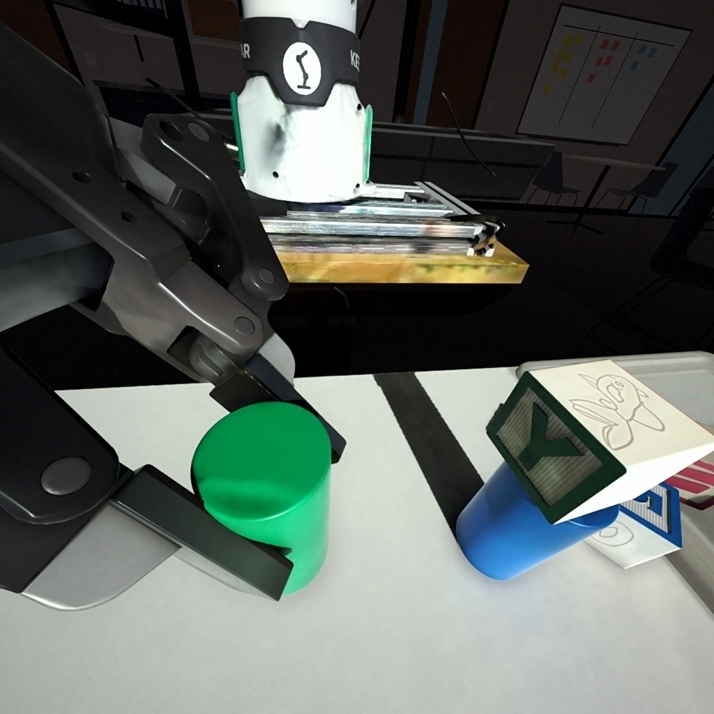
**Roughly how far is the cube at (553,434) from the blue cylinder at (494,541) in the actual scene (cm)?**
5.5

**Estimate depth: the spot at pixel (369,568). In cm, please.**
11.5

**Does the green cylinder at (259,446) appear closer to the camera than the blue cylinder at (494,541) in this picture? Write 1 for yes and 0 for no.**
1

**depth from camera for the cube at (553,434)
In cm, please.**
7.3

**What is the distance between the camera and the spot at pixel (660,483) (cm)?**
12.3

